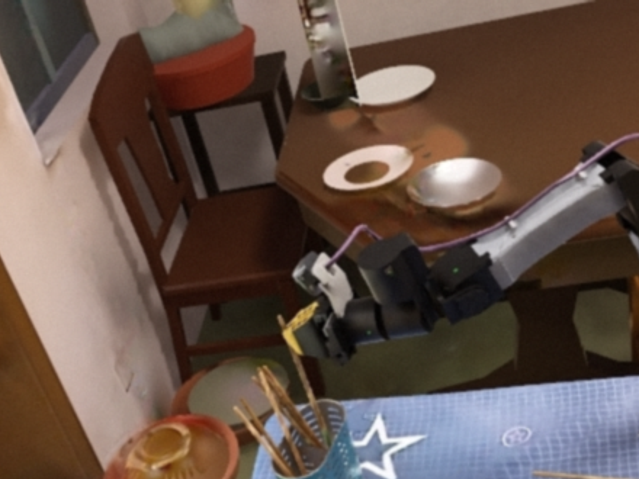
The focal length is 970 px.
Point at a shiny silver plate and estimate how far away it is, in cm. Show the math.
Position in the image: (449, 179)
Opposite edges: (406, 189), (501, 176)
Apparent size = √((501 - 406)² + (189 - 176)²) = 96 px
Physical size ≈ 19.7 cm
Depth = focal length · physical size / apparent size = 970 · 19.7 / 96 = 199.1 cm
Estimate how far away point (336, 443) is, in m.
1.319
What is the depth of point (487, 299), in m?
1.151
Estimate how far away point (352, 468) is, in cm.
137.5
